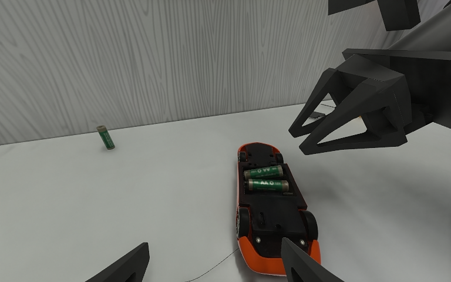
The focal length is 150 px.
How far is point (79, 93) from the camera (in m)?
0.320
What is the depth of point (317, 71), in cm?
50.4
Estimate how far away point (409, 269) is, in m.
0.140
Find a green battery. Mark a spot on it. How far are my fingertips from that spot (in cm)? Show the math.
Where the fingertips would meet: pixel (215, 247), depth: about 9.9 cm
Green battery: pixel (258, 184), depth: about 18.3 cm
Forward = object depth - fingertip depth = 18.3 - 9.9 = 8.4 cm
Right of the fingertips: about 4.8 cm
Down from the fingertips: about -1.7 cm
Total distance = sqrt(forward^2 + right^2 + down^2) = sqrt(8.4^2 + 4.8^2 + (-1.7)^2) = 9.8 cm
